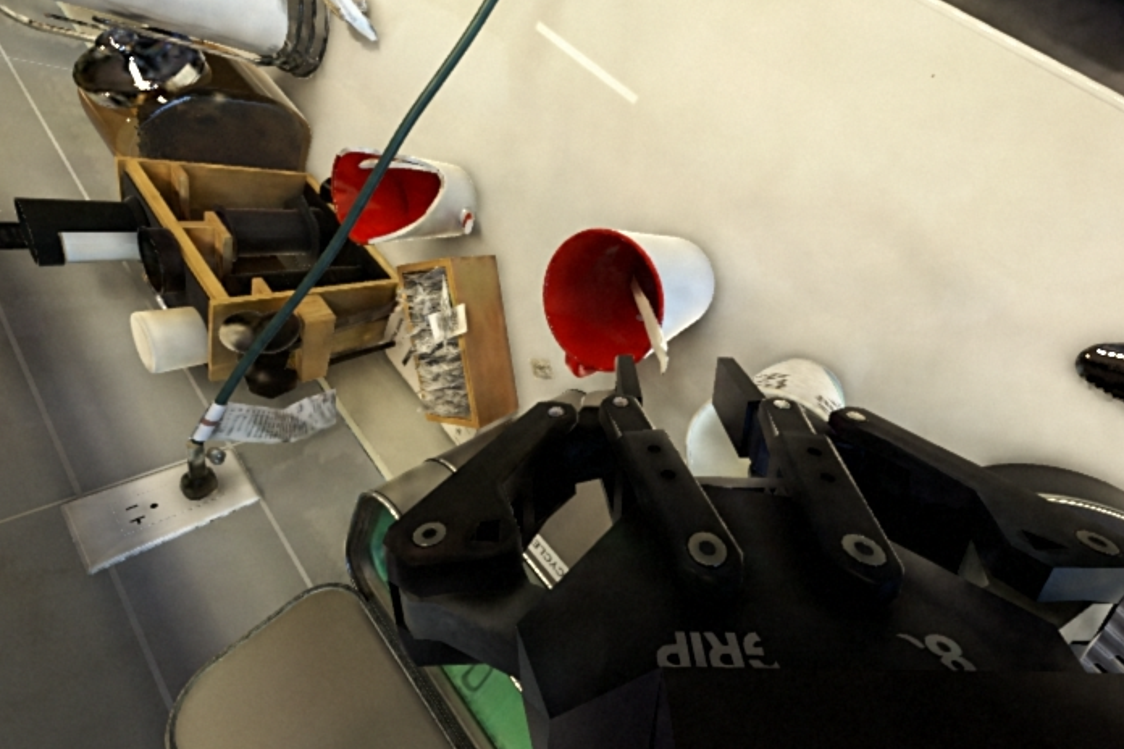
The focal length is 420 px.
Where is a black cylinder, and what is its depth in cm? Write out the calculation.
Position in the image: (55, 225)
Edge pixels: (82, 200), (83, 262)
Apparent span = √((83 - 82)² + (262 - 200)²) = 62 px
True span ≈ 6.4 cm
Distance = focal length · true span / apparent span = 420 · 6.4 / 62 = 43.4 cm
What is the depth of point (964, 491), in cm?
9.2
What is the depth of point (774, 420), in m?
0.11
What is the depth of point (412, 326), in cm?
46.2
